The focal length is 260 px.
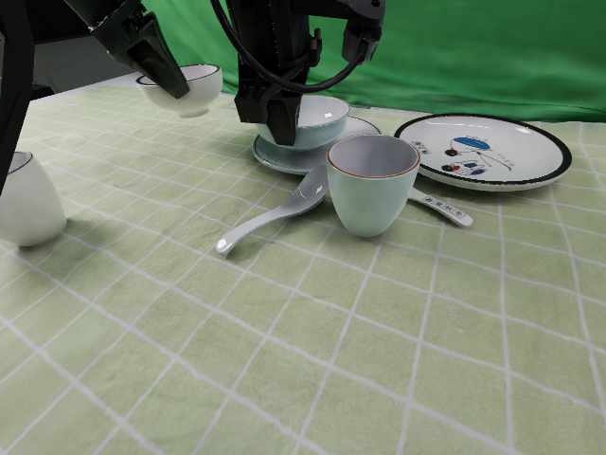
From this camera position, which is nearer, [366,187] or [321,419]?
[321,419]

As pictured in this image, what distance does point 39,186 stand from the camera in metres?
0.248

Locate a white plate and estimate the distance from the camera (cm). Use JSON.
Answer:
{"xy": [480, 154], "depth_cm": 31.7}

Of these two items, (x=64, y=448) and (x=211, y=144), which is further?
(x=211, y=144)

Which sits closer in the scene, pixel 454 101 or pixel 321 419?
pixel 321 419

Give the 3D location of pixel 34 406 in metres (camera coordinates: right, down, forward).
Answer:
(-0.162, 0.108, 0.162)

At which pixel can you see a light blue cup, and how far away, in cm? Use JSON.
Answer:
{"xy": [366, 201], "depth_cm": 19.1}

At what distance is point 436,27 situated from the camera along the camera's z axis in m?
0.376

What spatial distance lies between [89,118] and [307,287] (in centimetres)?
63.9

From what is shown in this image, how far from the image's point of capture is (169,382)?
164mm

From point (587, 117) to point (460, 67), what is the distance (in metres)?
0.181

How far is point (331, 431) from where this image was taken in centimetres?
13.7

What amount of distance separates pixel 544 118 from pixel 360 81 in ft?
0.946

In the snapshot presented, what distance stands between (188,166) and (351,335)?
31.6 centimetres

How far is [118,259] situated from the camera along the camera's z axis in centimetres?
23.9

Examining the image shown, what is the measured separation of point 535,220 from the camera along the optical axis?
0.233 meters

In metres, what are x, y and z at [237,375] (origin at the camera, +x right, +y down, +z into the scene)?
(-0.040, 0.092, 0.162)

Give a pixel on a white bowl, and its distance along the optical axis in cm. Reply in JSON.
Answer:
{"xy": [199, 96], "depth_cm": 33.9}

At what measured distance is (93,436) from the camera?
0.484ft

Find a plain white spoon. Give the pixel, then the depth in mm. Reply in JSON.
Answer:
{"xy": [316, 190], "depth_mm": 282}

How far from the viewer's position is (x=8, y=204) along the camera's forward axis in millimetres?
230
